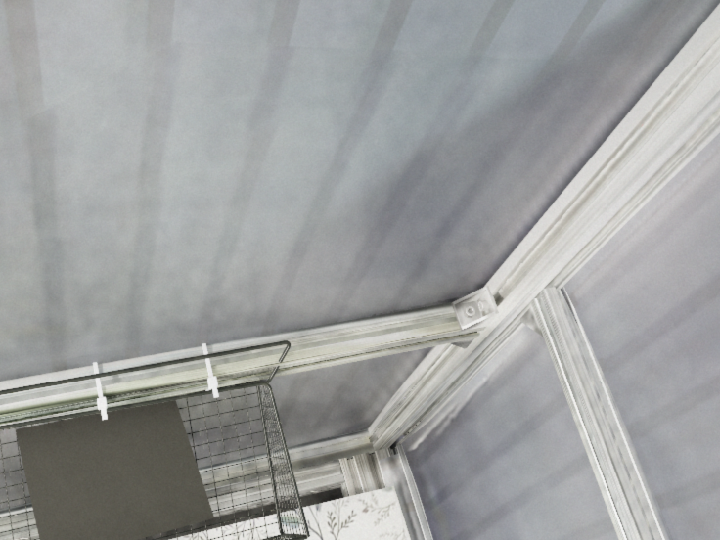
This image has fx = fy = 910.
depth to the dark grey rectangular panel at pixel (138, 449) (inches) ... 31.8
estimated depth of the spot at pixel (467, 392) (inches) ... 39.5
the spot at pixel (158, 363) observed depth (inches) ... 29.0
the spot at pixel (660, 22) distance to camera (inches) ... 20.4
